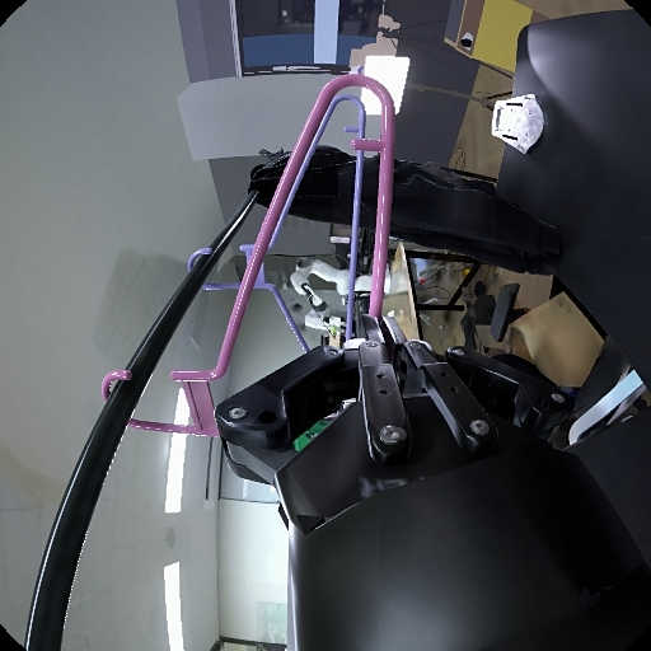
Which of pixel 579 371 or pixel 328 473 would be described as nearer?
pixel 328 473

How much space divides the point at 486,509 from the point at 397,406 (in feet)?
0.168

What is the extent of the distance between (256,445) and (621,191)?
0.738 metres

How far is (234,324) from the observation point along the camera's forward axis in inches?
6.39

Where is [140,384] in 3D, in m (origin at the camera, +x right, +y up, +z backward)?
(-0.140, -0.045, -0.199)

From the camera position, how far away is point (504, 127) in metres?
0.708

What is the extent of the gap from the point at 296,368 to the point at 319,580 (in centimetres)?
8.0

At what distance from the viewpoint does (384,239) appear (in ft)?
0.479

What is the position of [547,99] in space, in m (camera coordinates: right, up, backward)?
(0.594, 0.604, -0.498)

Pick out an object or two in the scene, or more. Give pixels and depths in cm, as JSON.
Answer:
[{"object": "black garment", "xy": [427, 216], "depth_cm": 60.6}, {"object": "pink hanger", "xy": [197, 382], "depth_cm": 18.0}, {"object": "black hanging rod", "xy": [71, 516], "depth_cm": 10.6}]

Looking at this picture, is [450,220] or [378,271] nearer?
[378,271]

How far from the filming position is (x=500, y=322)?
1.047 metres

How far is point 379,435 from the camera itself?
7.4 centimetres

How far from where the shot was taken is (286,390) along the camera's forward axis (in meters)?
0.099

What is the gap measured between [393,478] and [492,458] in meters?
0.034

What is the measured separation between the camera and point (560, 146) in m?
0.511

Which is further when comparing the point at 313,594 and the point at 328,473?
the point at 328,473

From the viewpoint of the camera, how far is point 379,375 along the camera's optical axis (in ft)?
0.328
